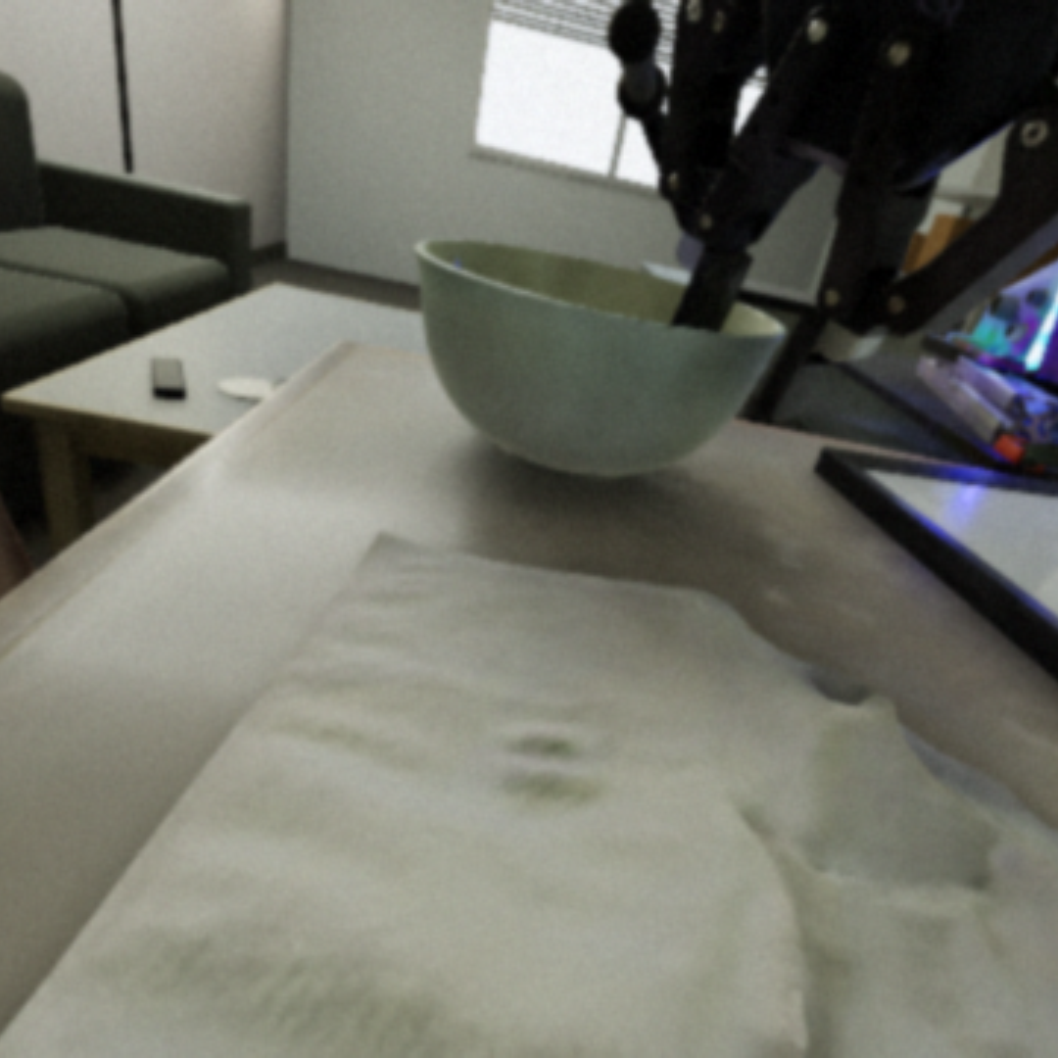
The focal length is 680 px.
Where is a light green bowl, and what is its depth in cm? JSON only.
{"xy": [492, 333], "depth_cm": 22.8}
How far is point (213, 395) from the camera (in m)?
1.092
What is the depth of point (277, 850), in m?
0.112
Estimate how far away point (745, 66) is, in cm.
21.9
